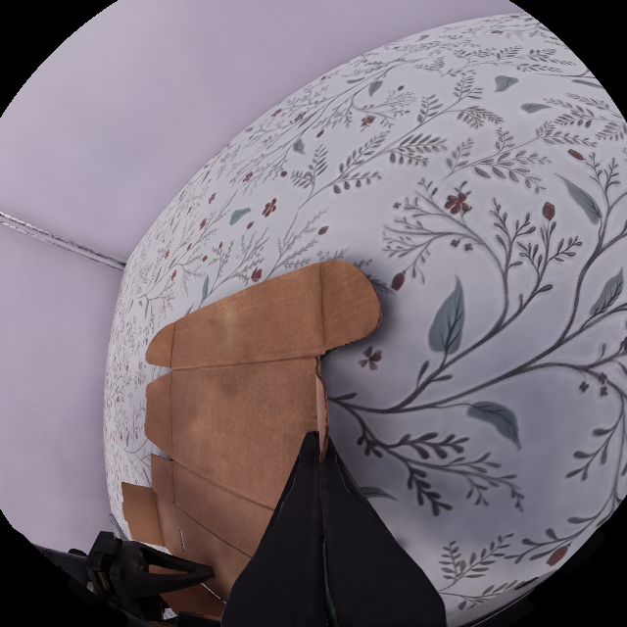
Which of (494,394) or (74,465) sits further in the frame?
(74,465)

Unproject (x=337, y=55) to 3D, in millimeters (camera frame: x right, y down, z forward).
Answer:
(32, -340, 211)

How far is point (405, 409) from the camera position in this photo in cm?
9.7

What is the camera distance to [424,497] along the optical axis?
0.079 metres

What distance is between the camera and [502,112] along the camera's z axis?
0.301 feet

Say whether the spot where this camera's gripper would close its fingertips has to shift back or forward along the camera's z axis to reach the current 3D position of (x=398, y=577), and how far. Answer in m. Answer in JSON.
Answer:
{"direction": "back", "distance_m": 0.067}

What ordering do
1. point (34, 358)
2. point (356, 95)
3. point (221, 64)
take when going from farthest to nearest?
point (34, 358), point (221, 64), point (356, 95)

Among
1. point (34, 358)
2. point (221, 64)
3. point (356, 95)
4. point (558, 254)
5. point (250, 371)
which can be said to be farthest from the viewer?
point (34, 358)

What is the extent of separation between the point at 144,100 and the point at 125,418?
19.70 inches

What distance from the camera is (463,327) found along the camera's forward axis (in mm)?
91

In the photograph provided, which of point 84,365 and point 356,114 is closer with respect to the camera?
point 356,114

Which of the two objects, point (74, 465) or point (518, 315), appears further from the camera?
point (74, 465)

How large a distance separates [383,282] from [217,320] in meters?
0.123

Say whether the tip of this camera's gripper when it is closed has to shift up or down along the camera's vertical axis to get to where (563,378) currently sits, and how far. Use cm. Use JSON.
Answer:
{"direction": "up", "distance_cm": 2.6}

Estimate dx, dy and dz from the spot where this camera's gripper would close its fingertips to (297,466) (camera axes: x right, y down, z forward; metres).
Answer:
(-0.006, -0.003, -0.024)

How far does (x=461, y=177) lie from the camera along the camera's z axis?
104 millimetres

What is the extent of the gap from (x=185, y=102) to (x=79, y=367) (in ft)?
2.172

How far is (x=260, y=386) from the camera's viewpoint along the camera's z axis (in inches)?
5.60

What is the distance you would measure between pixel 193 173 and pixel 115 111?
20.0 centimetres

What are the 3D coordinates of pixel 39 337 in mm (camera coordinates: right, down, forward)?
(-699, 61, 375)

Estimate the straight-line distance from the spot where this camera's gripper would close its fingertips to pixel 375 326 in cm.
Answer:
5.1

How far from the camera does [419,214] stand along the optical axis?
0.115 meters

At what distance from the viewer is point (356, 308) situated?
108mm

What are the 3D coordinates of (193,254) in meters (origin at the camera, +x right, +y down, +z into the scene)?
(-0.137, -0.068, 0.263)

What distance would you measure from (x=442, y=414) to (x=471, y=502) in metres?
0.041

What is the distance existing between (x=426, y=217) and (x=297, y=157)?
0.141 metres

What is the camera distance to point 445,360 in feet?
0.303
